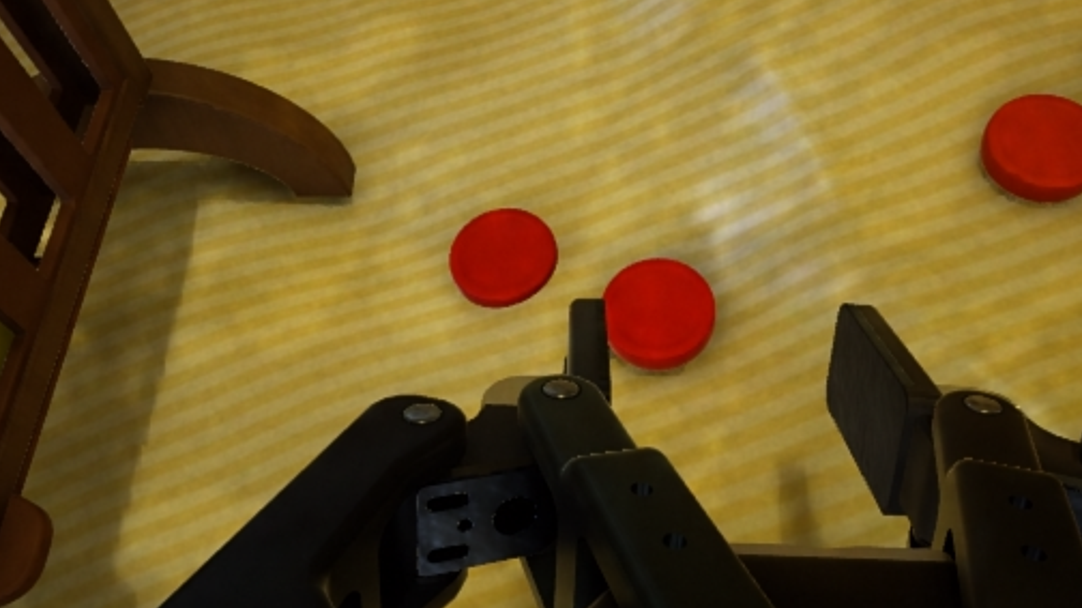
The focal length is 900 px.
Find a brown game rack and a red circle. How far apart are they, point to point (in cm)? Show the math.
Brown game rack: pixel (136, 104), depth ≈ 23.9 cm
Red circle: pixel (673, 297), depth ≈ 25.0 cm
Offset across the image ≈ 15.2 cm
Depth offset = 25.0 - 23.9 = 1.1 cm
Total distance = sqrt(offset across the image^2 + depth offset^2) = sqrt(15.2^2 + 1.1^2) = 15.2 cm
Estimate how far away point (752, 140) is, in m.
0.269
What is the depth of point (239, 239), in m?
0.282
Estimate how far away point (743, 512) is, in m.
0.224
